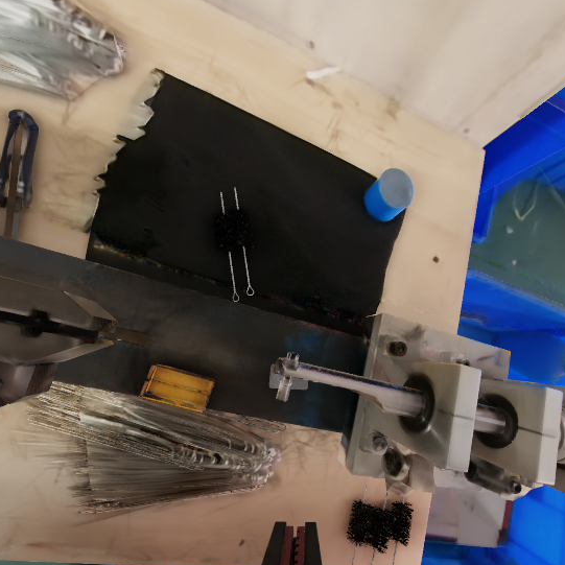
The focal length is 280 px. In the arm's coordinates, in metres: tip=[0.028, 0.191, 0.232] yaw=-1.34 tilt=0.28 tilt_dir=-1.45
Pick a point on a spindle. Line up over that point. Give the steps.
Spindle: at (415, 398)
Going straight down, the gripper lands at: (253, 423)
Gap right in the image ≈ 0.091 m
Gap up in the image ≈ 0.049 m
Image right, in the arm's axes = (cos(yaw), sin(yaw)) = (cos(-1.34), sin(-1.34)) = (0.229, -0.973)
Image up, in the arm's axes = (-sin(yaw), cos(yaw)) = (0.973, 0.229)
Move = gap right * image right + gap up * image up = 0.091 * (0.229, -0.973) + 0.049 * (0.973, 0.229) = (0.069, -0.077) m
Target = tip + move = (0.028, 0.191) + (0.069, -0.077) = (0.097, 0.114) m
Distance to move = sqrt(0.069^2 + (-0.077)^2) = 0.103 m
Already lined up (within 0.02 m)? 0.103 >= 0.02, so no
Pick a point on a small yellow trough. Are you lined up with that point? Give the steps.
Small yellow trough: at (193, 385)
Going straight down, the gripper lands at: (253, 423)
Gap right in the image ≈ -0.057 m
Gap up in the image ≈ 0.047 m
Image right, in the arm's axes = (cos(yaw), sin(yaw)) = (cos(-1.34), sin(-1.34)) = (0.229, -0.973)
Image up, in the arm's axes = (-sin(yaw), cos(yaw)) = (0.973, 0.229)
Move = gap right * image right + gap up * image up = -0.057 * (0.229, -0.973) + 0.047 * (0.973, 0.229) = (0.033, 0.066) m
Target = tip + move = (0.028, 0.191) + (0.033, 0.066) = (0.061, 0.257) m
Distance to move = sqrt(0.033^2 + 0.066^2) = 0.074 m
Lined up (within 0.02 m)? 0.074 >= 0.02, so no
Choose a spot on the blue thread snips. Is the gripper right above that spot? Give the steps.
Blue thread snips: at (24, 183)
Going straight down, the gripper lands at: (253, 423)
Gap right in the image ≈ -0.213 m
Gap up in the image ≈ 0.232 m
Image right, in the arm's axes = (cos(yaw), sin(yaw)) = (cos(-1.34), sin(-1.34)) = (0.229, -0.973)
Image up, in the arm's axes = (-sin(yaw), cos(yaw)) = (0.973, 0.229)
Move = gap right * image right + gap up * image up = -0.213 * (0.229, -0.973) + 0.232 * (0.973, 0.229) = (0.177, 0.260) m
Target = tip + move = (0.028, 0.191) + (0.177, 0.260) = (0.205, 0.451) m
Distance to move = sqrt(0.177^2 + 0.260^2) = 0.315 m
Lined up (within 0.02 m)? 0.315 >= 0.02, so no
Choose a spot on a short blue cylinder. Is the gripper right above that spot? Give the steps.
Short blue cylinder: at (380, 207)
Going straight down, the gripper lands at: (253, 423)
Gap right in the image ≈ 0.144 m
Gap up in the image ≈ 0.251 m
Image right, in the arm's axes = (cos(yaw), sin(yaw)) = (cos(-1.34), sin(-1.34)) = (0.229, -0.973)
Image up, in the arm's axes = (-sin(yaw), cos(yaw)) = (0.973, 0.229)
Move = gap right * image right + gap up * image up = 0.144 * (0.229, -0.973) + 0.251 * (0.973, 0.229) = (0.277, -0.083) m
Target = tip + move = (0.028, 0.191) + (0.277, -0.083) = (0.305, 0.108) m
Distance to move = sqrt(0.277^2 + (-0.083)^2) = 0.289 m
Lined up (within 0.02 m)? 0.289 >= 0.02, so no
